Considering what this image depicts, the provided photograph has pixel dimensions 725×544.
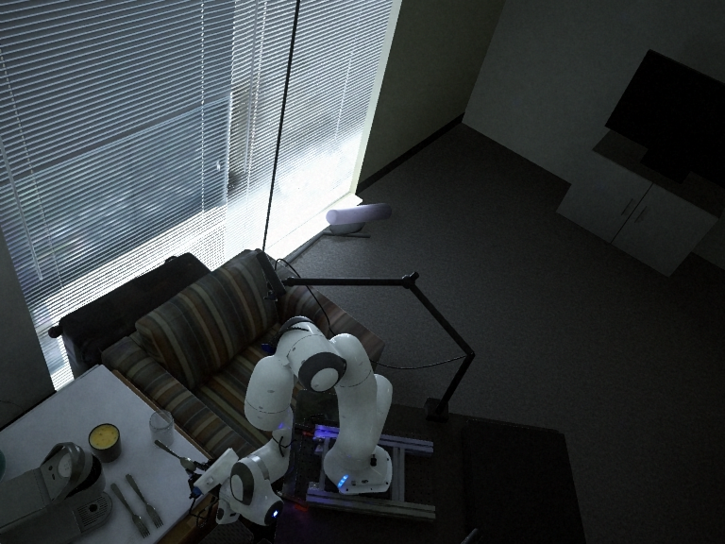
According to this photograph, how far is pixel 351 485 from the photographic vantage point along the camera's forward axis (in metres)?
1.82

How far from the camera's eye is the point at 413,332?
333.2cm

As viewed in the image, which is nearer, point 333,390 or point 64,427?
point 64,427

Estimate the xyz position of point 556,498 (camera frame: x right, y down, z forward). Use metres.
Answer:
(0.636, 0.742, 1.909)

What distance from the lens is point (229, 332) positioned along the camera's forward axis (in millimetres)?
2375

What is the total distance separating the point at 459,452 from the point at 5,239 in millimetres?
1693

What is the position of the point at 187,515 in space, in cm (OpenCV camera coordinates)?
(-54.7, 76.0, 181.9)

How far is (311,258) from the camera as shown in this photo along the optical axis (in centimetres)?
357.2

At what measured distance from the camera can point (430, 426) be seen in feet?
6.89

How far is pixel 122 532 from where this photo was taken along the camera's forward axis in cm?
171.2

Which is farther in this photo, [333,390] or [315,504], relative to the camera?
[333,390]

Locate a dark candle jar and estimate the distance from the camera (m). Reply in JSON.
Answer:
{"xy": [102, 433], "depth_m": 1.801}

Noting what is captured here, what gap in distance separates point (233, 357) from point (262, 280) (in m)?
0.34

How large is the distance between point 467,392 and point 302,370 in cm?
197.6

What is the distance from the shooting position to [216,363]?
236.2 cm

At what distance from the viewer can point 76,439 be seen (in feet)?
6.13

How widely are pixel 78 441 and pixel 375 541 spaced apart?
0.99 metres
